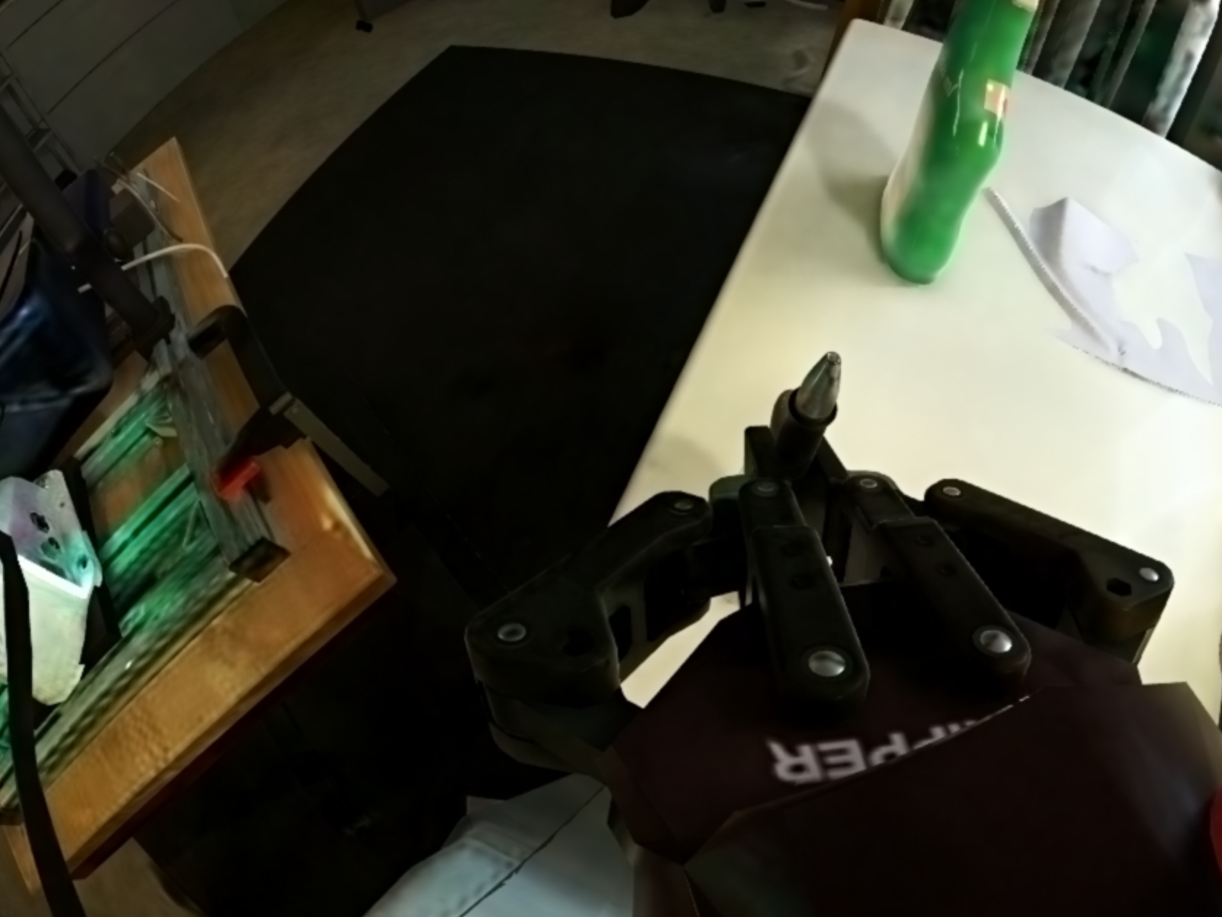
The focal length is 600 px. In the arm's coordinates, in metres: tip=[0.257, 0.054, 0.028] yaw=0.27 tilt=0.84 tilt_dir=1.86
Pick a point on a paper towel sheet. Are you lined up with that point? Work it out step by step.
Paper towel sheet: pixel (1092, 253)
Spot straight below the gripper: (740, 560)
Gap right in the image ≈ 0.307 m
Gap up in the image ≈ 0.218 m
Image right, in the arm's axes = (cos(yaw), sin(yaw)) = (cos(0.27), sin(0.27)) = (0.964, 0.267)
Image up, in the arm's axes = (-sin(yaw), cos(yaw)) = (-0.267, 0.964)
Move = gap right × image right + gap up × image up = 0.307 × (0.964, 0.267) + 0.218 × (-0.267, 0.964) = (0.238, 0.292) m
Goal = tip + move = (0.257, 0.054) + (0.238, 0.292) = (0.495, 0.346) m
Distance to move = √(0.238² + 0.292²) = 0.377 m
Lined up (within 0.02 m)? 0.377 ≥ 0.02, so no
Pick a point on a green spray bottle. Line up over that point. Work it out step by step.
Green spray bottle: pixel (986, 63)
Spot straight below the gripper: (740, 560)
Gap right in the image ≈ 0.147 m
Gap up in the image ≈ 0.219 m
Image right, in the arm's axes = (cos(yaw), sin(yaw)) = (cos(0.27), sin(0.27)) = (0.964, 0.267)
Image up, in the arm's axes = (-sin(yaw), cos(yaw)) = (-0.267, 0.964)
Move = gap right × image right + gap up × image up = 0.147 × (0.964, 0.267) + 0.219 × (-0.267, 0.964) = (0.083, 0.250) m
Goal = tip + move = (0.257, 0.054) + (0.083, 0.250) = (0.340, 0.304) m
Distance to move = √(0.083² + 0.250²) = 0.263 m
Lined up before the move (within 0.02 m)? 0.263 ≥ 0.02, so no
